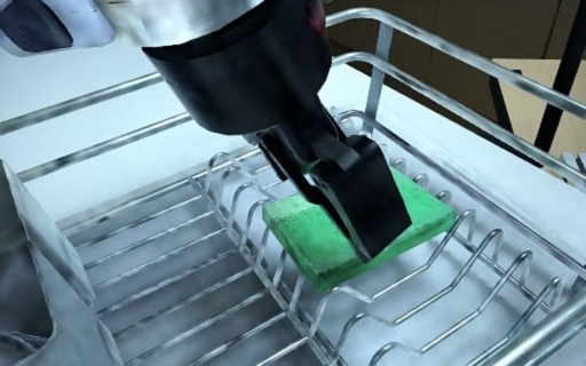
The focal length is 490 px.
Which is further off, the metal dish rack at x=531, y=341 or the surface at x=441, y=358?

the surface at x=441, y=358

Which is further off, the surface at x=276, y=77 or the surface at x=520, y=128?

the surface at x=520, y=128

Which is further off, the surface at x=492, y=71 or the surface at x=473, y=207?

the surface at x=473, y=207

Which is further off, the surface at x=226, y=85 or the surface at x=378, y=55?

the surface at x=378, y=55

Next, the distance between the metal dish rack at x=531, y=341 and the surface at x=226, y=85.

157 millimeters

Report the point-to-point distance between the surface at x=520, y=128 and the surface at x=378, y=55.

487 millimeters

